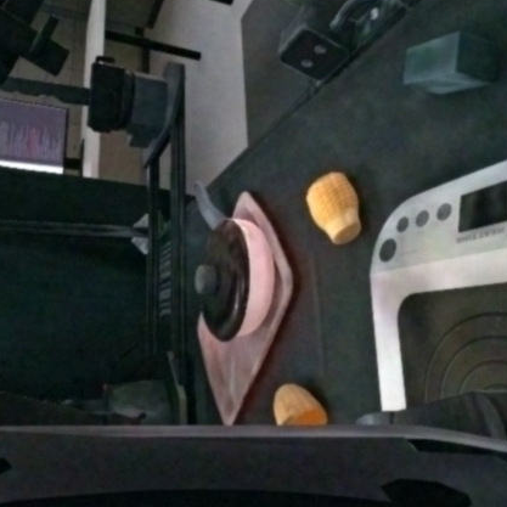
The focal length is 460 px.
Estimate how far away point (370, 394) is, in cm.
30.5
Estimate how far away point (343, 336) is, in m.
0.336
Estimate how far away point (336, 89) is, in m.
0.367
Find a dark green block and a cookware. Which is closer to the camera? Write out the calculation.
Dark green block: at (461, 68), depth: about 22.6 cm
Cookware: at (234, 266), depth: about 40.9 cm
Depths: 22.6 < 40.9
Closer to the camera: dark green block
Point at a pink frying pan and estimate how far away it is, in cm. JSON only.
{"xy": [264, 266], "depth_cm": 40.6}
